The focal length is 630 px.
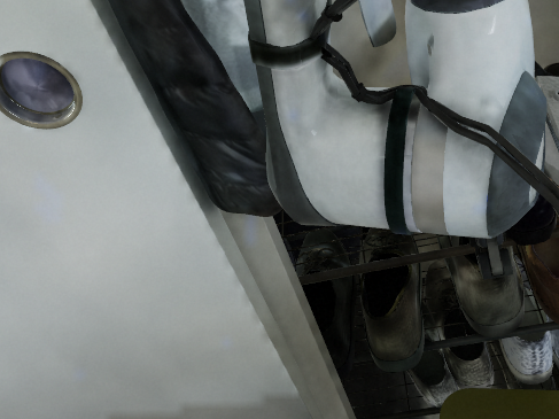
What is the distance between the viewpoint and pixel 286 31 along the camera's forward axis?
0.341 m

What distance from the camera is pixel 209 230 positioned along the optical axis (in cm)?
54.1

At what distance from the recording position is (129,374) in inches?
27.71

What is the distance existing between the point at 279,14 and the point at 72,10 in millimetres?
148

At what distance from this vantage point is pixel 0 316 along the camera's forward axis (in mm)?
627

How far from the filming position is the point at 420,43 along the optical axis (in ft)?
1.353

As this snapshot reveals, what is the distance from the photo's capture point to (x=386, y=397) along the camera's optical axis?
4.175 ft

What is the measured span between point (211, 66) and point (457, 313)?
92.0 cm

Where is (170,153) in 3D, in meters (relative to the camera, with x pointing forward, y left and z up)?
(0.481, 0.082, 0.043)

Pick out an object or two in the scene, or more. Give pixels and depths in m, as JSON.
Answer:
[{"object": "dark hanging garment", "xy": [171, 53], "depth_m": 0.419}, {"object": "shoe rack", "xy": [453, 250], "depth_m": 0.803}]

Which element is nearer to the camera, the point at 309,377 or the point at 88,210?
the point at 88,210

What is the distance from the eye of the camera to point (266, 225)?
0.609 metres

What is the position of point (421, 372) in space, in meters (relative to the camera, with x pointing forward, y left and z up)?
(1.155, -0.259, -0.296)

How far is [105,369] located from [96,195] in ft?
0.856

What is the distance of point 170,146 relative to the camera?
482mm

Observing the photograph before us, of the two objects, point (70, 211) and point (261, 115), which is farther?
point (261, 115)

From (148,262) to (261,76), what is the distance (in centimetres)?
25.6

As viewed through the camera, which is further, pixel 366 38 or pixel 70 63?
pixel 366 38
